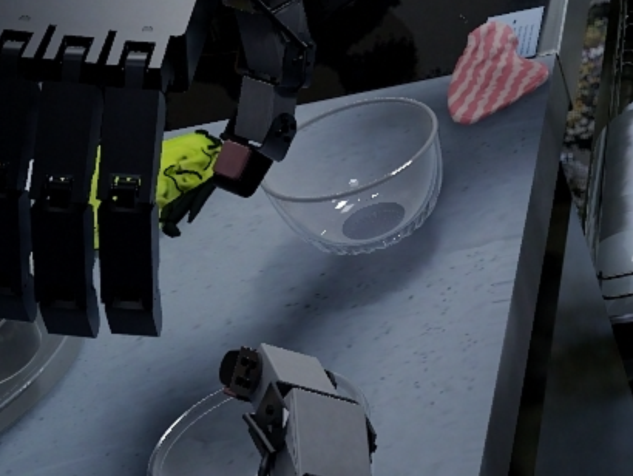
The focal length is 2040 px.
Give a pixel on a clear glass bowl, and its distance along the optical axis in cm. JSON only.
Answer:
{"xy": [357, 173], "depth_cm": 146.8}

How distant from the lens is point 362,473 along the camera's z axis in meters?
0.785

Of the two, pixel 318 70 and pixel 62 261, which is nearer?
pixel 62 261

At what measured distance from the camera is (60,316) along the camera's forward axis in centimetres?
109.2

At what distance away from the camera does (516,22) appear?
64.99 inches

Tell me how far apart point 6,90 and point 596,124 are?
51.39 inches

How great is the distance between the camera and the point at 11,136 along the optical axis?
105.5cm

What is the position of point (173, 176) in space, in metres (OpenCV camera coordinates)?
(-0.110, -0.047, 1.570)

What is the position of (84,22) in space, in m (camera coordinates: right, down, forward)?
(-0.122, -0.113, 1.078)

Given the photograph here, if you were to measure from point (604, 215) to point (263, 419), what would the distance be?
1180 mm

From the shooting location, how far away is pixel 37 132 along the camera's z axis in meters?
1.053

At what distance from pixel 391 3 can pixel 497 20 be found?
191 mm

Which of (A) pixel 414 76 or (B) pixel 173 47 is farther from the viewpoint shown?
(A) pixel 414 76

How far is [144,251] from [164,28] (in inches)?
4.64

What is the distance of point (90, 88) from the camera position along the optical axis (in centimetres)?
105.2

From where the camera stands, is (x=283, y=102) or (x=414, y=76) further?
(x=414, y=76)

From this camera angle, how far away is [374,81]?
1.644m

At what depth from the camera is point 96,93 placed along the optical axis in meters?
1.056
